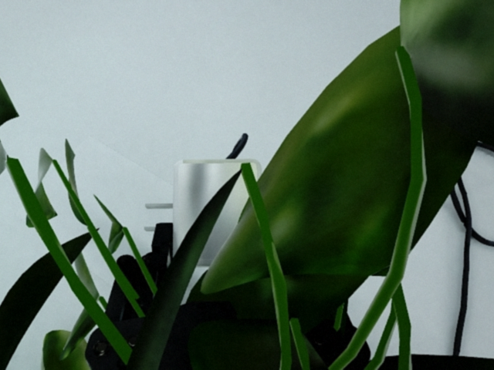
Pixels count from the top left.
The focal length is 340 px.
Along the approach axis only, how far from the fingertips to the black cable @ (x=466, y=256)?
0.085 m along the approach axis.
gripper to the black cable @ (x=466, y=256): go left or go right?
Right.
